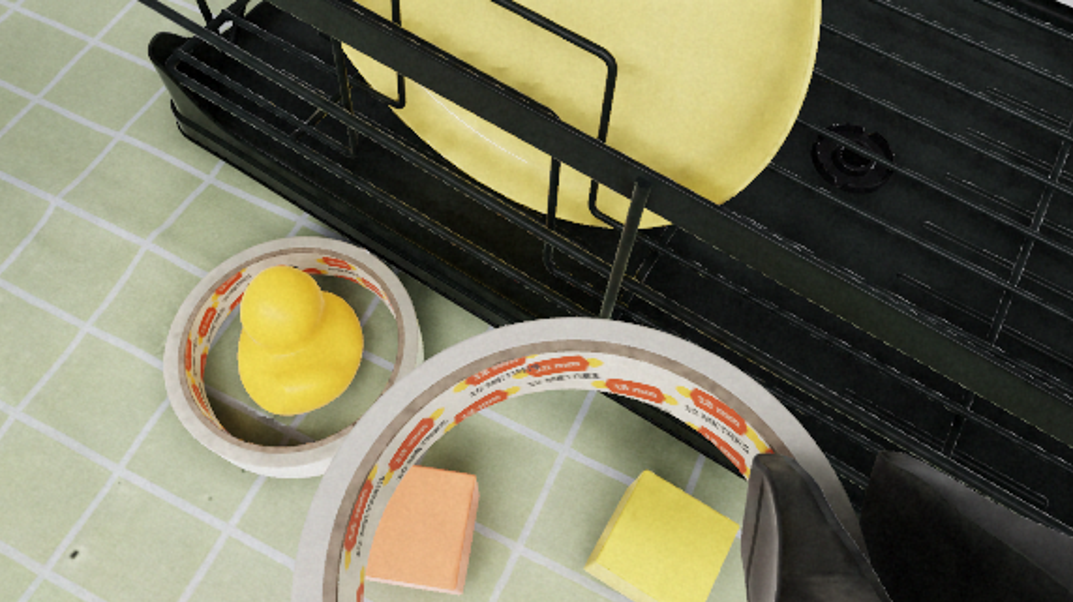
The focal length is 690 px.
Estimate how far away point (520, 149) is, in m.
0.284
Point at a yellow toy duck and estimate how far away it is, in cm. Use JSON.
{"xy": [278, 364], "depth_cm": 24.3}
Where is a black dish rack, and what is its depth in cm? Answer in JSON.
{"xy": [841, 285], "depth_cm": 14.5}
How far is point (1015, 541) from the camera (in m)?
0.082
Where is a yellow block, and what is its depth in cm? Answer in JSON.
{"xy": [670, 571], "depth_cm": 21.0}
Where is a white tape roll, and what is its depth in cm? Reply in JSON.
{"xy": [462, 379], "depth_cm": 12.4}
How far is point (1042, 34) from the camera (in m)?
0.337
